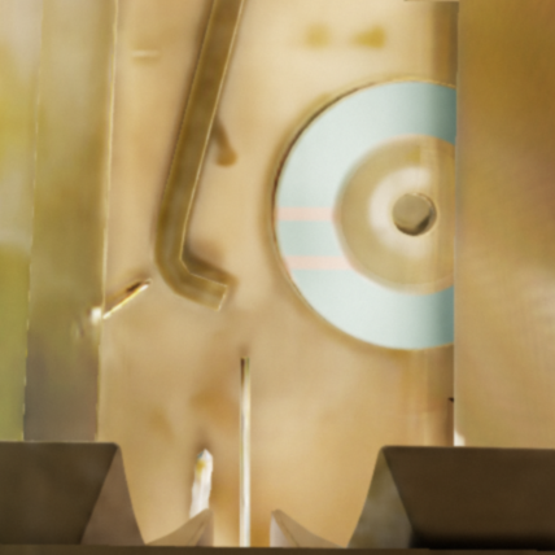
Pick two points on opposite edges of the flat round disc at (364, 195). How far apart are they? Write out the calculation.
True span ≈ 9.3 cm
Endpoints: (362, 340), (366, 87)
Span in pixels = √((366 - 362)² + (340 - 87)²) = 253 px
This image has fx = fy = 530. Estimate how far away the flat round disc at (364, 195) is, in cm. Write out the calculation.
Distance = focal length × true span / span in pixels = 530 × 9.3 / 253 = 19.5 cm
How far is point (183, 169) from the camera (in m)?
0.193
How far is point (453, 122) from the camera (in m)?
0.196
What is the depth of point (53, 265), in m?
0.201
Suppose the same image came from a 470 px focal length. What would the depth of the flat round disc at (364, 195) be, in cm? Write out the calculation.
Distance = focal length × true span / span in pixels = 470 × 9.3 / 253 = 17.3 cm
